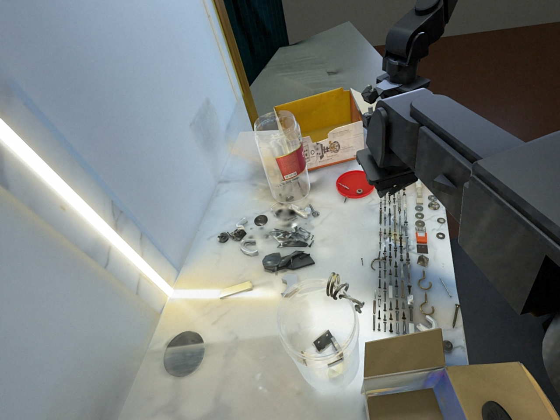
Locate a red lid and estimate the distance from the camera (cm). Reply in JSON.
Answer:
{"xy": [351, 180], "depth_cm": 82.7}

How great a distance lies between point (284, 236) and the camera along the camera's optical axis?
741 millimetres

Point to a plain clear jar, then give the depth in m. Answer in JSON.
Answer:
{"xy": [337, 369], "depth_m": 0.401}

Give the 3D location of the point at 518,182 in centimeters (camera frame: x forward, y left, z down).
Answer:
(18.7, -15.1, -1.8)

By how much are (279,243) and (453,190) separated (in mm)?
499

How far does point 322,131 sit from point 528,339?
916 mm

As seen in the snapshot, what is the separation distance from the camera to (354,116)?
3.053 feet

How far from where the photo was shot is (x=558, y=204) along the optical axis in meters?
0.167

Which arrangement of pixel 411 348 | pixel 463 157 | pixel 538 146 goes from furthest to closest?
pixel 411 348 > pixel 463 157 > pixel 538 146

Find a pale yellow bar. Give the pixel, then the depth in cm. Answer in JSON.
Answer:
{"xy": [241, 287], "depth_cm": 66.3}

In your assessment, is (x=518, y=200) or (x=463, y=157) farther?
(x=463, y=157)

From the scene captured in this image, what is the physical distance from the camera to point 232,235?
0.776 m

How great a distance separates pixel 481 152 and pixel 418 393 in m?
0.415

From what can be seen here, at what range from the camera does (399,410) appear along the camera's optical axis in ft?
1.519

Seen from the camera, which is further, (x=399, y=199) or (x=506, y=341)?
(x=506, y=341)

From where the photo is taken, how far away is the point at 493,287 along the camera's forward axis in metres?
1.025

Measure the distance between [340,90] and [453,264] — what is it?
0.766 meters

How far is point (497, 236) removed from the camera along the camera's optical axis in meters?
0.206

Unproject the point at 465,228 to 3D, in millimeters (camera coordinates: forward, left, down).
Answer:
(247, -156, 15)

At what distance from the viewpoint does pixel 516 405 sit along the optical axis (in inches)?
14.44
